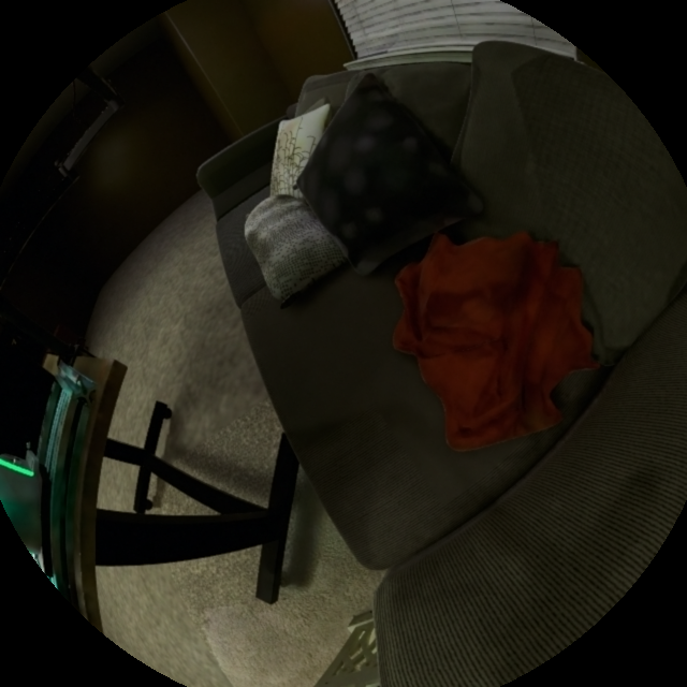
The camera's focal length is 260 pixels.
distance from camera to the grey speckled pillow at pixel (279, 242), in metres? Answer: 0.692 m
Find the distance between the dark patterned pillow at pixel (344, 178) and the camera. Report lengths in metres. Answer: 0.526 m
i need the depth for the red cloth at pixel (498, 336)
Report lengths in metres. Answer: 0.363 m
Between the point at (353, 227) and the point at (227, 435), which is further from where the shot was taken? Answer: the point at (227, 435)
